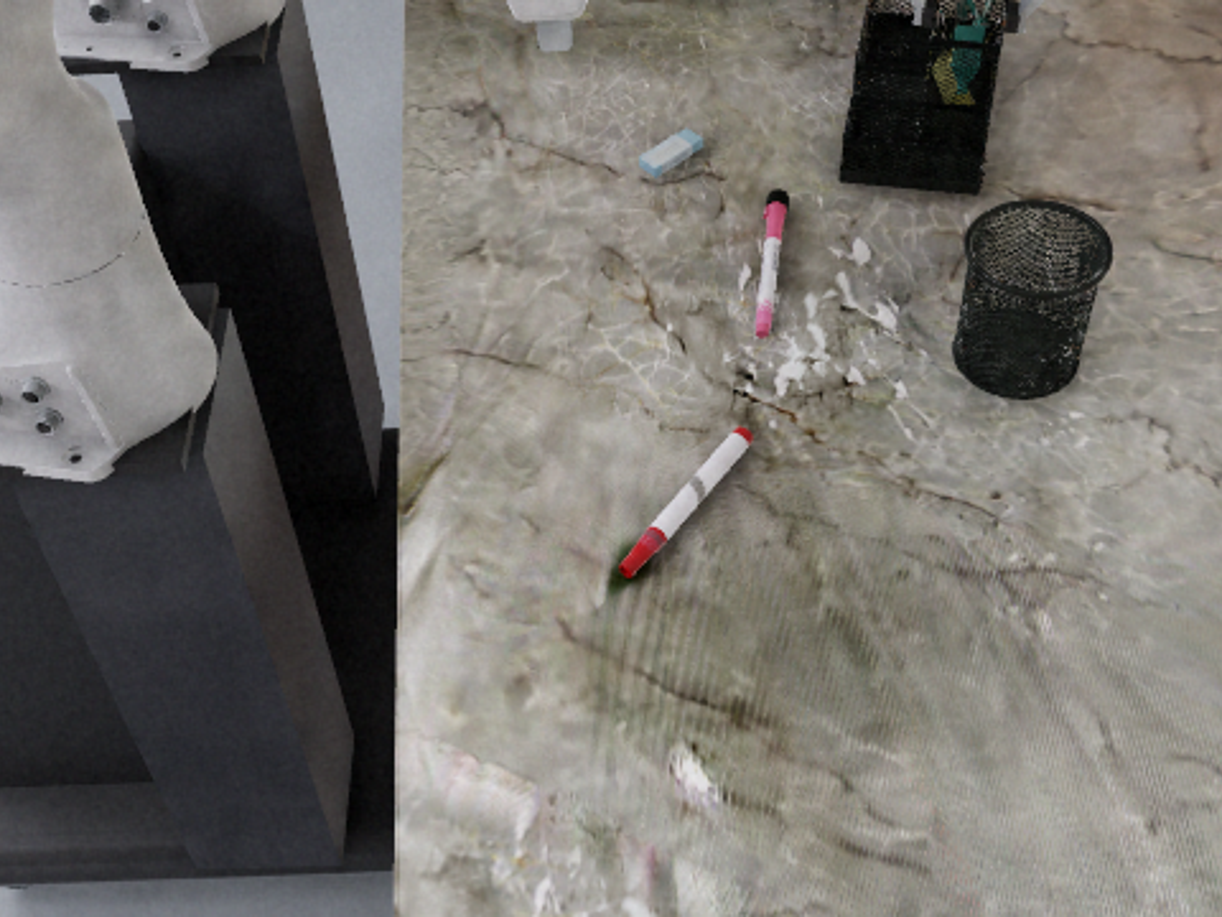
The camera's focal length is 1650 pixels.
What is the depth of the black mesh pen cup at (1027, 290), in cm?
105.1
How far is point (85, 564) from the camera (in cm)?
119.9
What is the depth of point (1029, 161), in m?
1.22
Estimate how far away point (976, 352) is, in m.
1.10
